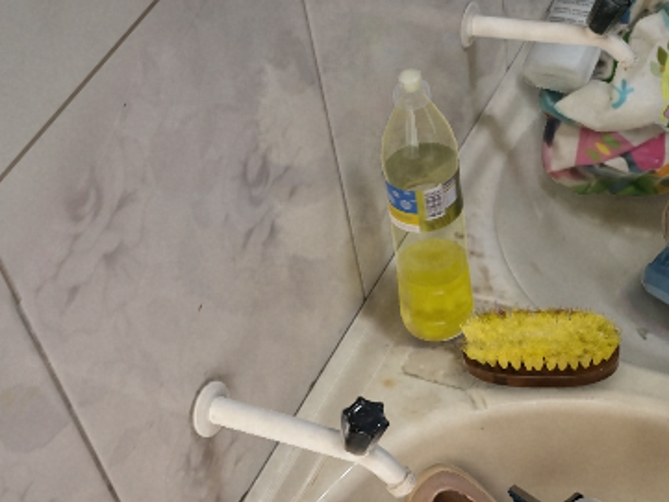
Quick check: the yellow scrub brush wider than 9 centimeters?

no

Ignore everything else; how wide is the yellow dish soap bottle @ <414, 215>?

5.7 centimeters

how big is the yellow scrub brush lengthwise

12.2 centimeters

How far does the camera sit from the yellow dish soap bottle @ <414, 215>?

96.7 centimeters

